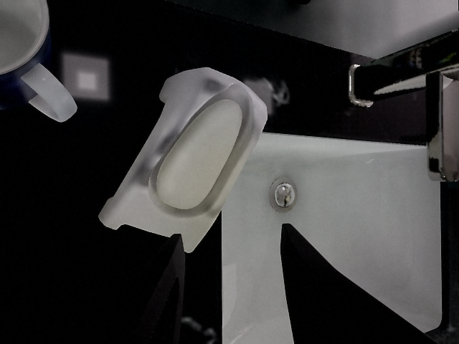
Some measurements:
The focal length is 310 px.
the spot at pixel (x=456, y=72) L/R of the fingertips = right
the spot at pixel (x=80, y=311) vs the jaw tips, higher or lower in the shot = lower
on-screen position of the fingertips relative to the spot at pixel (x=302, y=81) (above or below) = below
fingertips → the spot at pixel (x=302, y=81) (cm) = 30.2
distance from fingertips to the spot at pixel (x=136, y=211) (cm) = 14.5
